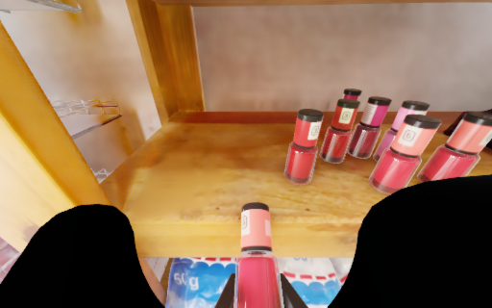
sideways offset the red nail polish bottle at <307, 161> vs gripper
Answer in inches.

2 inches to the right

Determine the vertical component, in the gripper camera image, of the red nail polish bottle at <307, 161>'s offset from the gripper's pointing line. Answer in inches.

3 inches up

gripper pushed 1 inch where it points... still short of the red nail polish bottle at <307, 161>?

yes

